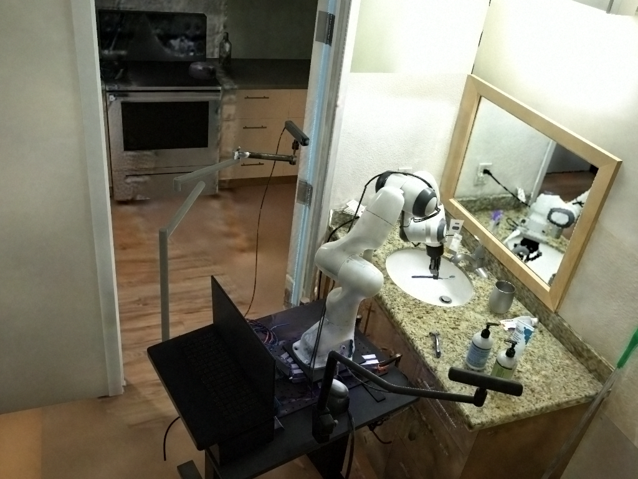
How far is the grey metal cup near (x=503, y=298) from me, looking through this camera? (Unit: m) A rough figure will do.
The distance from the camera to the grey metal cup near (x=503, y=298) is 2.2 m.
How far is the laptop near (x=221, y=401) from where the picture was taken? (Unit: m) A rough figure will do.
The depth of the laptop near (x=221, y=401) is 1.7 m.
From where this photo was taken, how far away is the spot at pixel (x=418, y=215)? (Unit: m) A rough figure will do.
The spot at pixel (x=418, y=215) has a depth from the camera of 2.0 m.
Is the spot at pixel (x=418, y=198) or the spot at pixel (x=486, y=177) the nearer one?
Of the spot at pixel (x=418, y=198) and the spot at pixel (x=486, y=177), the lower depth value goes to the spot at pixel (x=418, y=198).
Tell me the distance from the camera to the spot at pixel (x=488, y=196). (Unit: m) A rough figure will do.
The range from the camera to the spot at pixel (x=488, y=196) is 2.5 m.
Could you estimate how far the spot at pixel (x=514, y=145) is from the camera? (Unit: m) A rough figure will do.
The spot at pixel (x=514, y=145) is at a depth of 2.3 m.
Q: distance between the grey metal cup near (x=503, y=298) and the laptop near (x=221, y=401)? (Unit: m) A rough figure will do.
A string stretched from the grey metal cup near (x=503, y=298) to the laptop near (x=221, y=401) would measure 1.1 m.
